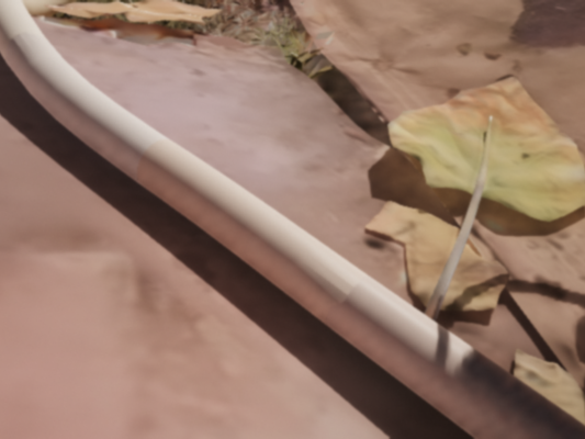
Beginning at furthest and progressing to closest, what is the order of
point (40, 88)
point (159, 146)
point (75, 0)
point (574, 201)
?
point (75, 0) > point (574, 201) > point (40, 88) > point (159, 146)

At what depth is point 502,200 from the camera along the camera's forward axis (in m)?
0.35

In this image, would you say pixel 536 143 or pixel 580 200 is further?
pixel 536 143

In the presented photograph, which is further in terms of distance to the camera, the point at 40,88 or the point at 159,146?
the point at 40,88

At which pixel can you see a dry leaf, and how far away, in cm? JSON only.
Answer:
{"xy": [142, 14], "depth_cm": 49.2}

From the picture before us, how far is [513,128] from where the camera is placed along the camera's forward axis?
16.44 inches

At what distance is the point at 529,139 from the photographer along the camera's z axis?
404 mm

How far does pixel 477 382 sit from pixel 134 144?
196mm

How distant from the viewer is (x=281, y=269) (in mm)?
262

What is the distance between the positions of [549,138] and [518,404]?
24.5cm

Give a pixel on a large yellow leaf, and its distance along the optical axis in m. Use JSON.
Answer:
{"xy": [519, 169], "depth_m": 0.374}

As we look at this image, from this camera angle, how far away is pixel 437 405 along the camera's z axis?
23.2 cm

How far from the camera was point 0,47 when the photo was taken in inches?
14.17

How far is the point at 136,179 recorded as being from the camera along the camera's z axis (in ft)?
1.01

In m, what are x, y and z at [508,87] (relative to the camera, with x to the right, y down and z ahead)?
(0.162, -0.099, 0.454)

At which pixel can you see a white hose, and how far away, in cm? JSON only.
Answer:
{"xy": [318, 271], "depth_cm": 25.5}

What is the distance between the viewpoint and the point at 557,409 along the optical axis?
21.9 cm

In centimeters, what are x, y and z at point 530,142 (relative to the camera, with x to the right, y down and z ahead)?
(15.8, -5.1, 40.2)

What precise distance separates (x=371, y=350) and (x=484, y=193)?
15.3 centimetres

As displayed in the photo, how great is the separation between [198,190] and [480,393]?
15.2 centimetres
